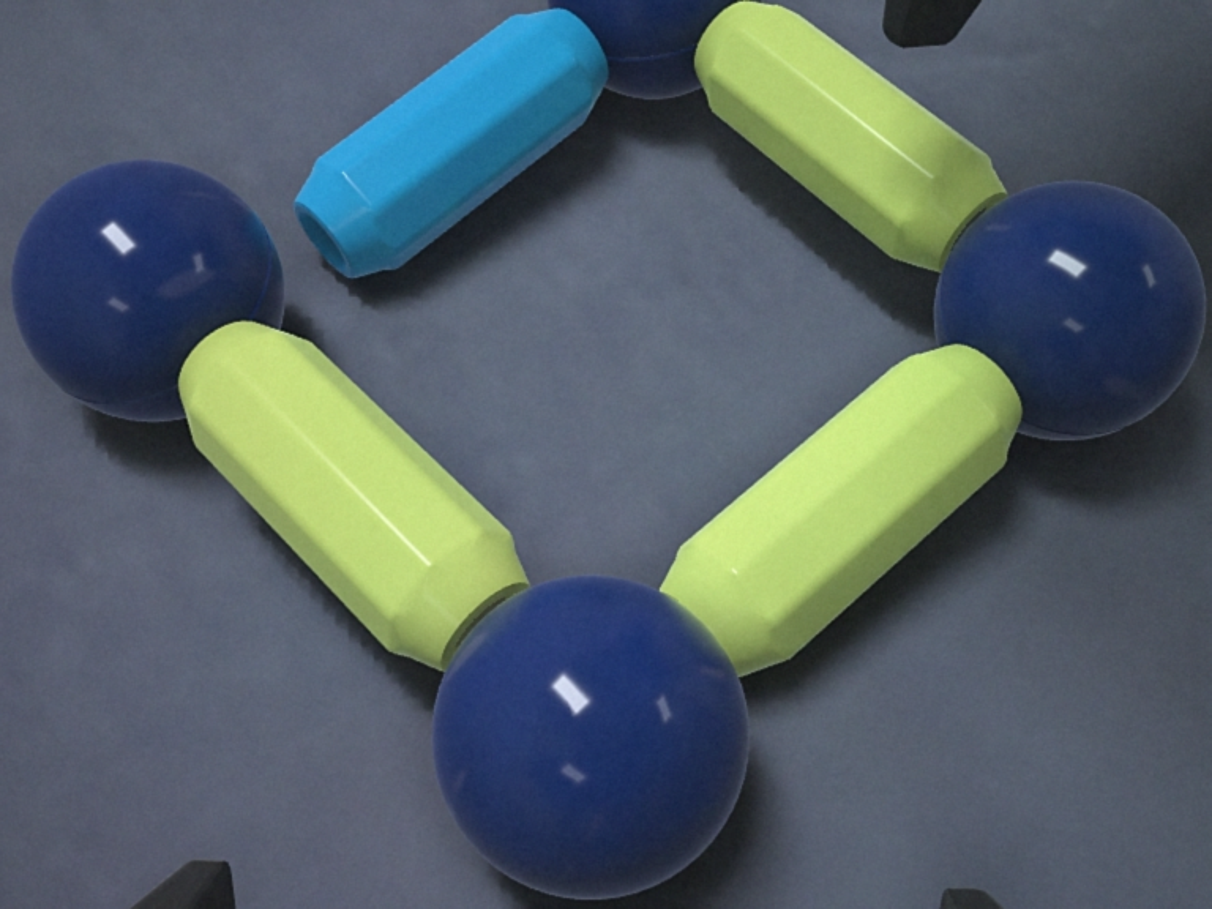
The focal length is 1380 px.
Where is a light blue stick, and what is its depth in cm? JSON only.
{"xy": [482, 97], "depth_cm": 20.0}
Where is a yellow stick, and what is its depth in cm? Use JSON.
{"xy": [329, 471], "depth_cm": 15.7}
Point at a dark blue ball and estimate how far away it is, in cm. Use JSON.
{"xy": [635, 780], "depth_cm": 13.4}
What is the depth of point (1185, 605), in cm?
18.0
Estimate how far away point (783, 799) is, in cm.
16.4
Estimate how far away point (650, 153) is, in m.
0.223
